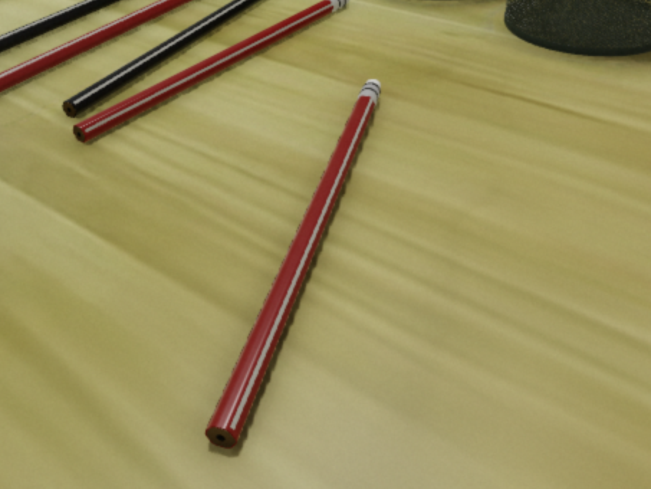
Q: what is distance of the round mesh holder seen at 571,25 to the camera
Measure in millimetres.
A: 321 millimeters.
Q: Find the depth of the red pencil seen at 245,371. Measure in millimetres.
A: 167 millimeters.
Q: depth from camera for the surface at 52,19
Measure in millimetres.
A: 358 millimeters.
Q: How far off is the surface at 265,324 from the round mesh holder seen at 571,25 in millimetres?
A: 222 millimeters.
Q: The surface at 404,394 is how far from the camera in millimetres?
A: 172 millimeters.
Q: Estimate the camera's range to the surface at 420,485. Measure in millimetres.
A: 152 millimeters.
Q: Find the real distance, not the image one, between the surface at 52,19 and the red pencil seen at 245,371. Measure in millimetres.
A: 271 millimeters.
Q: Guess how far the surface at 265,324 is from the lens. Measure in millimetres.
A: 180 millimeters.
